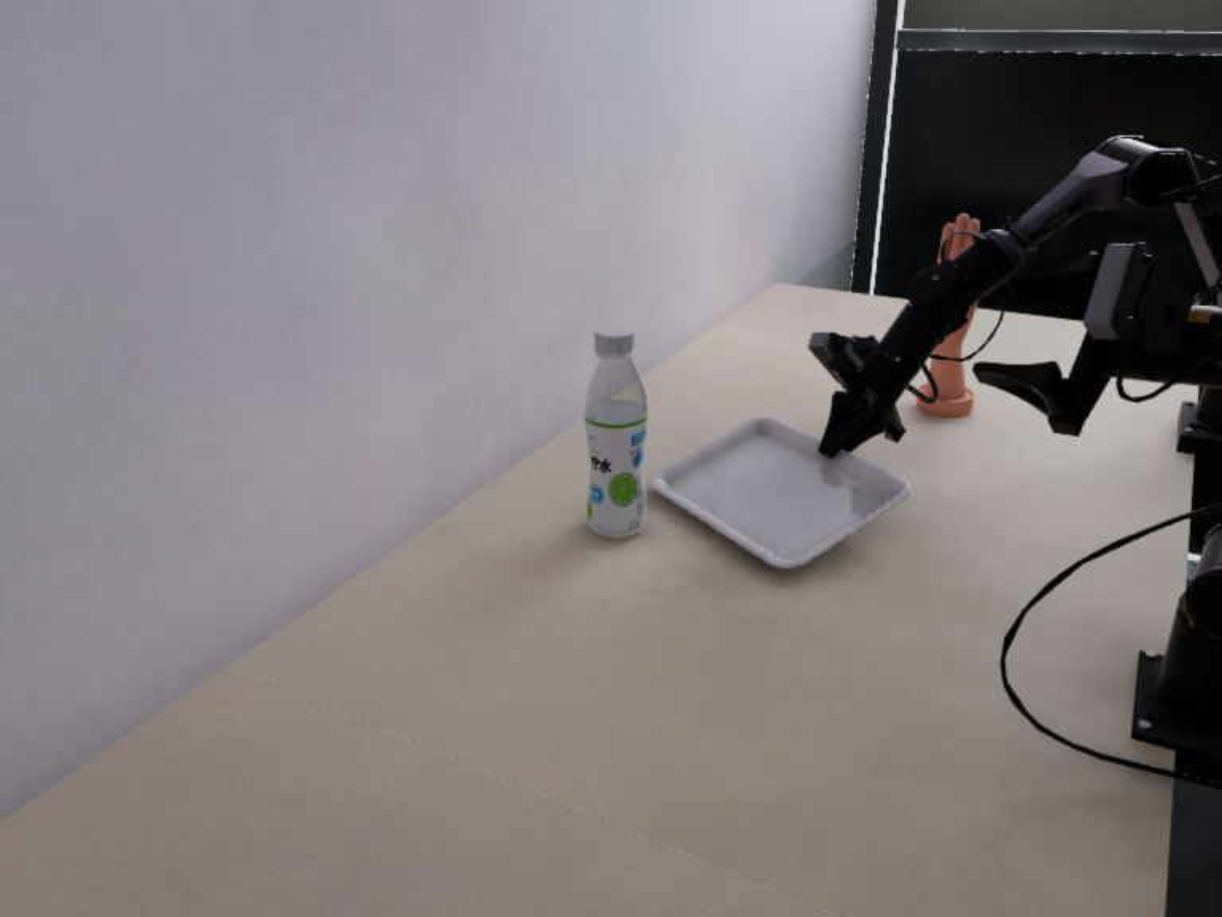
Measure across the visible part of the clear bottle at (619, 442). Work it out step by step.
Real size: about 6.0 cm
Edge pixels: (587, 442), (644, 442)
Apparent size = 644 - 587 = 57 px
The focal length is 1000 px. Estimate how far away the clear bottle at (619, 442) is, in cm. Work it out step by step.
Distance from the camera = focal length * real size / apparent size = 1000 * 6.0 / 57 = 105.3 cm
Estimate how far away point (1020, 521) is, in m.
1.117
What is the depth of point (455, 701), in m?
0.852
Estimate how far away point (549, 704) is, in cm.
84.7
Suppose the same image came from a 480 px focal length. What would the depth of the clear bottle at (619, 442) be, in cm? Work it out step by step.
Distance from the camera = focal length * real size / apparent size = 480 * 6.0 / 57 = 50.5 cm
